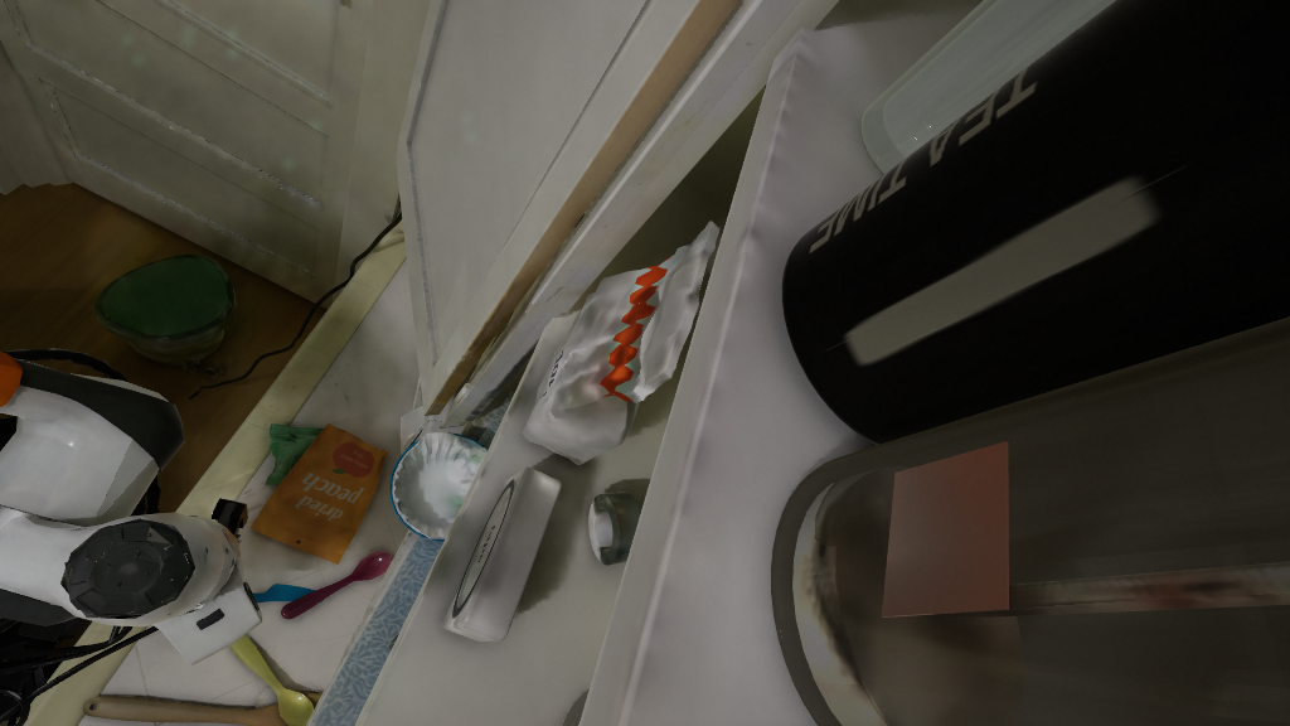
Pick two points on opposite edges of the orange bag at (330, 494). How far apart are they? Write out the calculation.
Real span ~ 13.0 cm
Edge pixels: (287, 473), (365, 512)
Span in pixels = sqrt((365 - 287)**2 + (512 - 473)**2) = 87 px
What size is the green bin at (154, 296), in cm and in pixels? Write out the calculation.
Real span ~ 29.6 cm
Edge pixels: (152, 262), (183, 364)
Span in pixels = sqrt((183 - 152)**2 + (364 - 262)**2) = 107 px
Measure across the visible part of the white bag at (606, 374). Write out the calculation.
Real span ~ 16.4 cm
Edge pixels: (561, 454), (681, 247)
Span in pixels = sqrt((681 - 561)**2 + (454 - 247)**2) = 239 px
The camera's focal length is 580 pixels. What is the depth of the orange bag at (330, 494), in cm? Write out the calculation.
Depth = focal length * real span / span in pixels = 580 * 13.0 / 87 = 86.7 cm
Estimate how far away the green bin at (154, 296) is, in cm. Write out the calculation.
Depth = focal length * real span / span in pixels = 580 * 29.6 / 107 = 160.4 cm
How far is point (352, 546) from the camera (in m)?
0.92
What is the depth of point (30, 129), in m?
1.49
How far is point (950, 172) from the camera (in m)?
0.13
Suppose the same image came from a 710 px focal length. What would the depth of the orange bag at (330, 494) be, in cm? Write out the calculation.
Depth = focal length * real span / span in pixels = 710 * 13.0 / 87 = 106.1 cm
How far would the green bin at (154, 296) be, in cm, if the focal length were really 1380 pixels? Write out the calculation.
Depth = focal length * real span / span in pixels = 1380 * 29.6 / 107 = 381.8 cm
